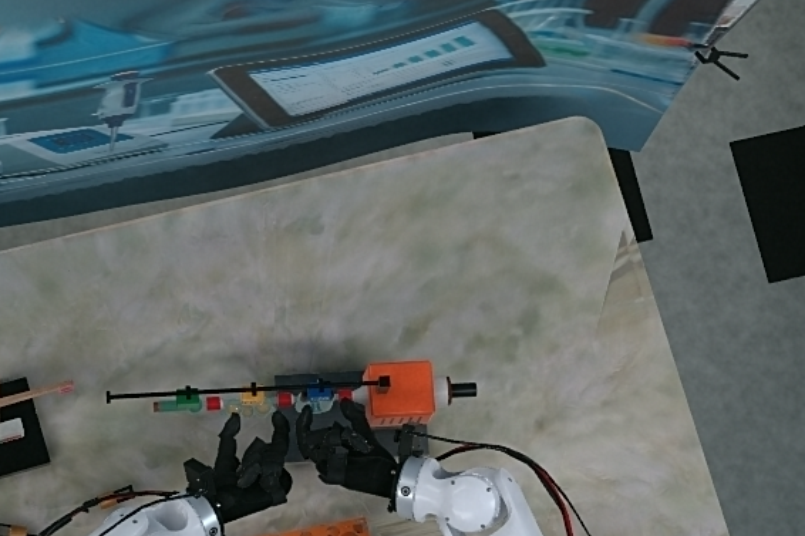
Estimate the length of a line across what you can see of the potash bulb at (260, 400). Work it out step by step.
True span: about 9.2 cm
Opposite edges: (220, 400), (291, 400)
Apparent span = 291 - 220 = 71 px
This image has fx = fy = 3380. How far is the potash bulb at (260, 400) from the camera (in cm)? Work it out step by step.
Depth = focal length * true span / apparent span = 3380 * 9.2 / 71 = 438.0 cm
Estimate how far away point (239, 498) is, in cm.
426.9
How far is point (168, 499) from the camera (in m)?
4.182
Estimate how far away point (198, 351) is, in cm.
453.3
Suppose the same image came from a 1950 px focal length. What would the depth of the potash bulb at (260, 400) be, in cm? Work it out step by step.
Depth = focal length * true span / apparent span = 1950 * 9.2 / 71 = 252.7 cm
